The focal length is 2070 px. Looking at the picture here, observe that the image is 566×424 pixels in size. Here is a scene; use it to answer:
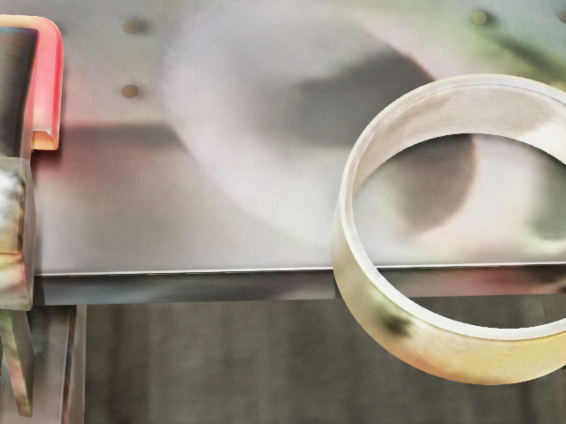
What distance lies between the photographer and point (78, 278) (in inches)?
22.63

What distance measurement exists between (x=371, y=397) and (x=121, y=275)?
38.21 inches

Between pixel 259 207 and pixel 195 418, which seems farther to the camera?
pixel 195 418

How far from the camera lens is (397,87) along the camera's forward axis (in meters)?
0.61

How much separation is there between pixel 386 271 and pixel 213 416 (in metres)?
0.96

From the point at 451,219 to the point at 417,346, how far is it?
49 mm

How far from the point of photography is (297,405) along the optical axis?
5.011 feet

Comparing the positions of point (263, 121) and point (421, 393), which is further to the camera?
point (421, 393)

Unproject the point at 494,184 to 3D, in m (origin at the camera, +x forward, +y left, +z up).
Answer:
(0.589, -0.060, 0.008)

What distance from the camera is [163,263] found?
0.57 metres

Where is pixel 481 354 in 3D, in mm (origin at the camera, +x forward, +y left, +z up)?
(541, -52, -37)

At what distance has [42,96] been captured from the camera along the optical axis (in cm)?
58.5

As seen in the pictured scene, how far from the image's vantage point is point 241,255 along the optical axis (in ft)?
1.89

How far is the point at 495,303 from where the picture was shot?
1.58 m

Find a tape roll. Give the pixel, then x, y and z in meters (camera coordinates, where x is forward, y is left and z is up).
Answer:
[441,112], at (0.582, -0.045, 0.028)

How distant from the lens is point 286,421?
152.0 cm

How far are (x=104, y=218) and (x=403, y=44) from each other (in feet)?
0.35

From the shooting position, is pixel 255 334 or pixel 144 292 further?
pixel 255 334
